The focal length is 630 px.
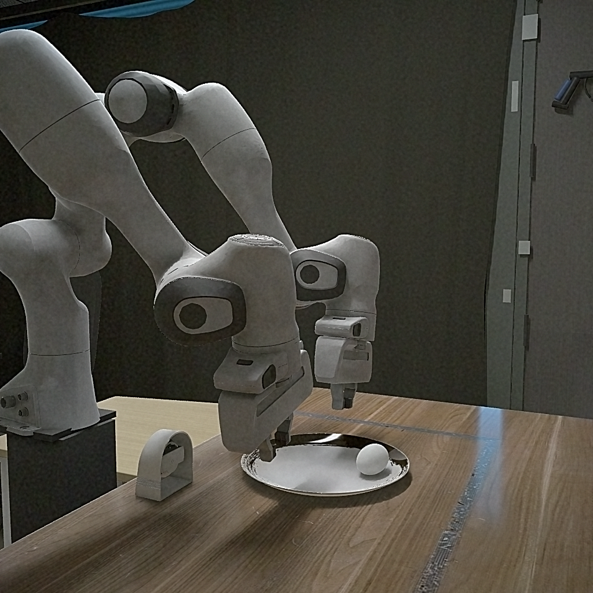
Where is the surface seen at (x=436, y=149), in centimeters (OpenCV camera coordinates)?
(54.5, -57.2, 246.4)

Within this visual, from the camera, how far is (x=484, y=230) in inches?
95.20

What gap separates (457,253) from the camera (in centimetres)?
246.9

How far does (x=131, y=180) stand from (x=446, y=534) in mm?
581

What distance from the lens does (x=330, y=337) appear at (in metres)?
1.028

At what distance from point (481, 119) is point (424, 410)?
57.39 inches

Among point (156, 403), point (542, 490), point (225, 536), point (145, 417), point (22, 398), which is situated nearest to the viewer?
point (225, 536)

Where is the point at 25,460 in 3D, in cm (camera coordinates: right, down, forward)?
(-50.5, 30.5, 118.1)

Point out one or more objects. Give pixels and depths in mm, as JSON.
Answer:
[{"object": "white timer", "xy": [166, 476], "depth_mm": 910}, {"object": "white egg", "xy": [371, 454], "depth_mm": 948}]

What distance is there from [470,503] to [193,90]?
2.525 feet

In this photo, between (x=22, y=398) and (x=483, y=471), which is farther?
(x=22, y=398)

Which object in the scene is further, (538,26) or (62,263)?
(538,26)

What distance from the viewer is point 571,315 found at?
2.367 m

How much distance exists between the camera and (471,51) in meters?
2.379

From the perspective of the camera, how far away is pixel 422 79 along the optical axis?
2465 mm

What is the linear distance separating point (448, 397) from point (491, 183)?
33.50 inches

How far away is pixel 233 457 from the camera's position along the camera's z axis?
1044 mm

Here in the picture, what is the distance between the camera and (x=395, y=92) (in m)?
2.499
